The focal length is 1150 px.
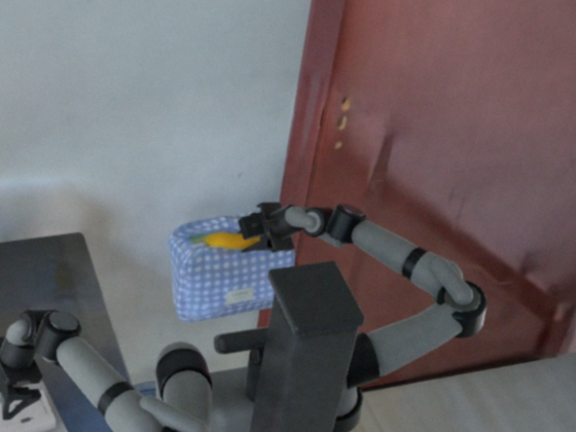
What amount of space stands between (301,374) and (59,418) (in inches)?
21.67

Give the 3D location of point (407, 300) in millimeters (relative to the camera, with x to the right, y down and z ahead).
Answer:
(315, 223, 3020)

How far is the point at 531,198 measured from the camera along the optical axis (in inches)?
115.19

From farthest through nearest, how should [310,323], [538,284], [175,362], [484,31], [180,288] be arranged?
[538,284] → [484,31] → [180,288] → [175,362] → [310,323]

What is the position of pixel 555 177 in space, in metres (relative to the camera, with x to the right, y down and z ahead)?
(0.673, -0.097, 2.908)

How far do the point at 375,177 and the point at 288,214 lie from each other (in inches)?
19.68

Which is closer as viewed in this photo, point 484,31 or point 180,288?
point 180,288

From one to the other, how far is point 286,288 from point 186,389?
0.863ft

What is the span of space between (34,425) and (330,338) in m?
0.62

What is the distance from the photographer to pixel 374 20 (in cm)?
239.0

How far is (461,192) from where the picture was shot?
282.4cm

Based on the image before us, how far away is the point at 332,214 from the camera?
219.2 centimetres

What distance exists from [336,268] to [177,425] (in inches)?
13.13

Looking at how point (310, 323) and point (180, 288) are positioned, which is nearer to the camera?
point (310, 323)

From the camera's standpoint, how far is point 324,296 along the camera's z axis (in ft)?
5.52

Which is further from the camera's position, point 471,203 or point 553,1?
point 471,203

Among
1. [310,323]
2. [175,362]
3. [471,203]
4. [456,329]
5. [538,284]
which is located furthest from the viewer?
[538,284]

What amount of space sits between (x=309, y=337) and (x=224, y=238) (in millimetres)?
697

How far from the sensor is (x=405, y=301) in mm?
3019

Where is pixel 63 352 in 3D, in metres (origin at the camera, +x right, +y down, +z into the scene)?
(-0.348, 0.211, 1.761)

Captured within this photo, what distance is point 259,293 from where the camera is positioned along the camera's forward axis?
2412 mm

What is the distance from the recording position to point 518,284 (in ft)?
10.29

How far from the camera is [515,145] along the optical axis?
278.2cm
